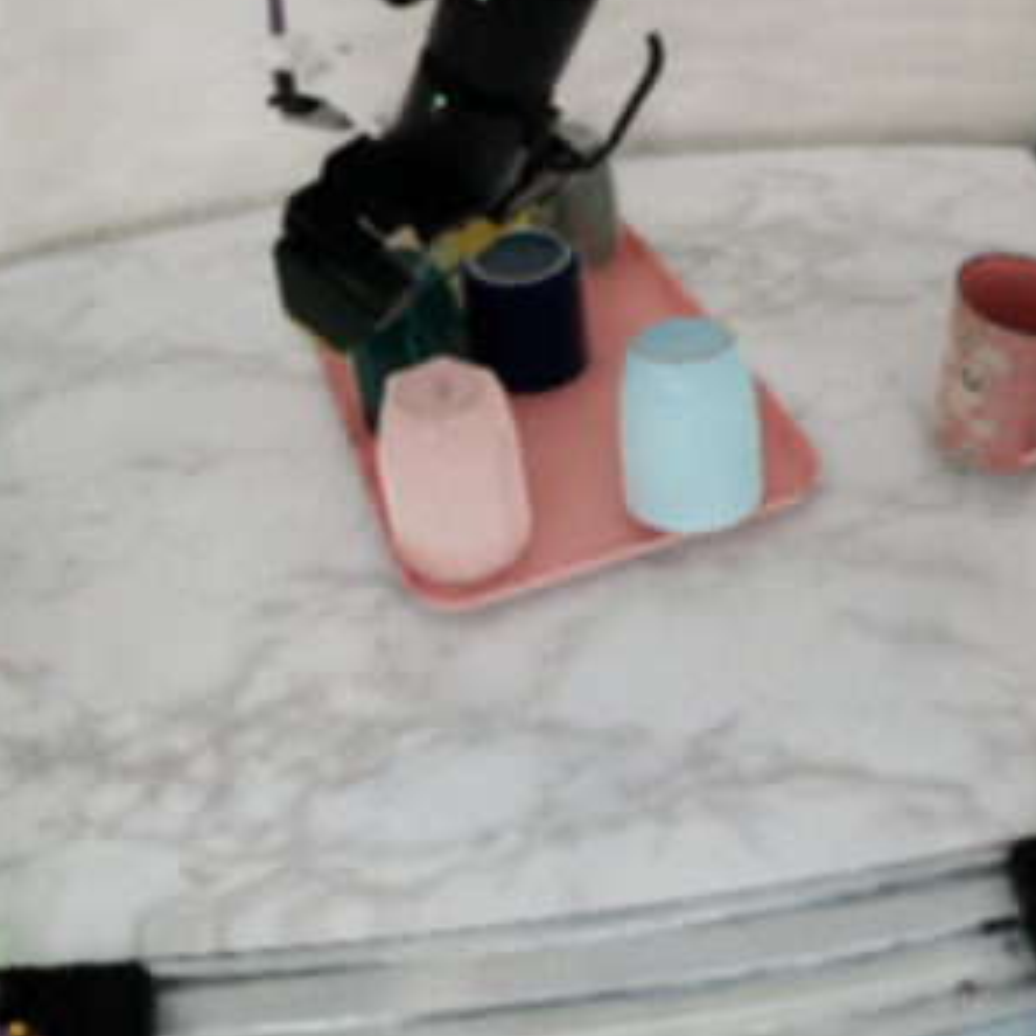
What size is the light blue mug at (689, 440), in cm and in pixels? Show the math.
Actual span: about 12.1 cm
Edges: (683, 319), (694, 531)
Span in the image = sqrt((694 - 683)^2 + (531 - 319)^2) = 212 px
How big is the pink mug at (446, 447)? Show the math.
Actual span: about 12.7 cm
Edges: (432, 360), (469, 580)
Span in the image = sqrt((469 - 432)^2 + (580 - 360)^2) = 223 px
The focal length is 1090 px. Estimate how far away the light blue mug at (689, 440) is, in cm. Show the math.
Depth = focal length * actual span / span in the image = 1090 * 12.1 / 212 = 62.2 cm
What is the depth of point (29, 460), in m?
0.734
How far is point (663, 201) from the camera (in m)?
0.885
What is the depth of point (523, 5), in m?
0.336
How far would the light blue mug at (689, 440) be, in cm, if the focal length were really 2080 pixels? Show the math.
Depth = focal length * actual span / span in the image = 2080 * 12.1 / 212 = 118.7 cm
